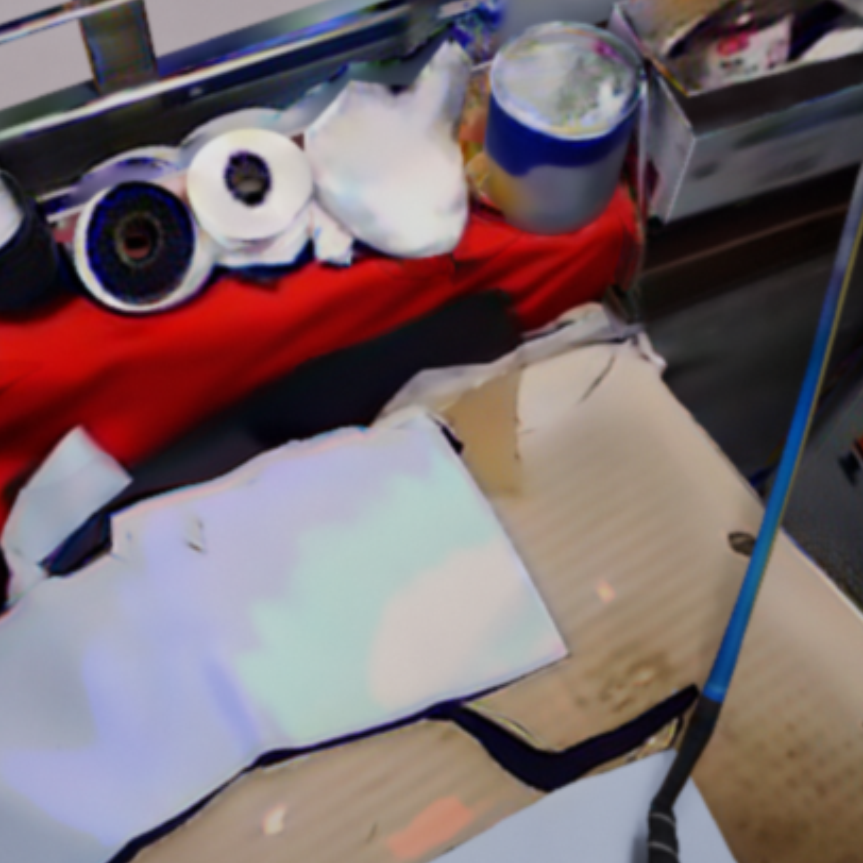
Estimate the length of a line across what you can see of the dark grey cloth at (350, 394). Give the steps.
Physical span ≈ 40.4 cm
Opposite edges: (104, 504), (514, 322)
Apparent span = √((514 − 104)² + (504 − 322)²) = 449 px
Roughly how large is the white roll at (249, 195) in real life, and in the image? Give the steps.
Physical span ≈ 11.0 cm
Opposite edges: (249, 129), (249, 256)
Apparent span = 256 − 129 = 127 px
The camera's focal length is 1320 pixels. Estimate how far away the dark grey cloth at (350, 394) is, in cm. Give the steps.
Distance from the camera = focal length × physical span / apparent span = 1320 × 40.4 / 449 = 118.8 cm
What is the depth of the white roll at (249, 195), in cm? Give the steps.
Distance from the camera = focal length × physical span / apparent span = 1320 × 11.0 / 127 = 114.3 cm
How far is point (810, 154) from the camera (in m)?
1.099
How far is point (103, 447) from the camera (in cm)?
115.7
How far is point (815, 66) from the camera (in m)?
1.191
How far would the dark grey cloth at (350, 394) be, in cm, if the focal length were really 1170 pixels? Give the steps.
Distance from the camera = focal length × physical span / apparent span = 1170 × 40.4 / 449 = 105.3 cm
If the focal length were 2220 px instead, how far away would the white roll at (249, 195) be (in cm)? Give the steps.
Distance from the camera = focal length × physical span / apparent span = 2220 × 11.0 / 127 = 192.3 cm
